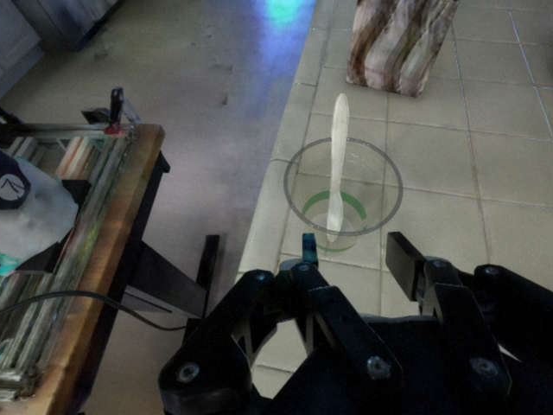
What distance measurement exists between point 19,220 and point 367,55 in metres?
0.555

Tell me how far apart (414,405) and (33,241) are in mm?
567

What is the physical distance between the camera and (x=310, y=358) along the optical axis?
0.275 ft

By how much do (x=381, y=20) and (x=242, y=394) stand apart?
420 mm

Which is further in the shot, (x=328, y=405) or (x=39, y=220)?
(x=39, y=220)

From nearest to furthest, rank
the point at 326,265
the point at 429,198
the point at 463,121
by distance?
the point at 326,265
the point at 429,198
the point at 463,121

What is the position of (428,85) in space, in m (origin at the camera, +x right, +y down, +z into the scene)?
(0.239, -0.192, 0.429)

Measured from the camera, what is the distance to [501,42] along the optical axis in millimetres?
469

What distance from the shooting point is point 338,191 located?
0.891ft

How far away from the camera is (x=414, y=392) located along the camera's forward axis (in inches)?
2.65

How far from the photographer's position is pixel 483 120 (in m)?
0.386

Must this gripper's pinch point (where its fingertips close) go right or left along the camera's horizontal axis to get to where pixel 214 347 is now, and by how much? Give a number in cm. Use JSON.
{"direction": "left", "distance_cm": 6.2}

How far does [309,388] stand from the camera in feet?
0.237

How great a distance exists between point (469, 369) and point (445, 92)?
0.465 meters

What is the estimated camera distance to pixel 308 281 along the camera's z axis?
0.364 ft

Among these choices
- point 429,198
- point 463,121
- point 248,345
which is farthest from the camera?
point 463,121

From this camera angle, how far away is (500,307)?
11.5cm

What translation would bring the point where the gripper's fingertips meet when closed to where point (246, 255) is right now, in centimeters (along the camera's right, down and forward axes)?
(-7.6, 3.0, 14.8)

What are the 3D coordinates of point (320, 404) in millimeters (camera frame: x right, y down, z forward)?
(11, 48, 68)

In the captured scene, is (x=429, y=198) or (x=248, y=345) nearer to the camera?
(x=248, y=345)

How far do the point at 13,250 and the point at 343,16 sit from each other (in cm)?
68.6

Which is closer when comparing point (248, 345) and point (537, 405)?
point (537, 405)

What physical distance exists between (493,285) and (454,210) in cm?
25.3

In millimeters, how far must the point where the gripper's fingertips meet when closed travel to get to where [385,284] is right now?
151

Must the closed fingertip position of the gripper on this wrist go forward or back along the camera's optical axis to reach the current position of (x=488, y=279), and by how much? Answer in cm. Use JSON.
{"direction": "back", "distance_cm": 6.1}

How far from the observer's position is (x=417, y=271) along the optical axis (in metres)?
0.127

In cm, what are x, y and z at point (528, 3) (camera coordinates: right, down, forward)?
(49.2, -39.8, 52.2)
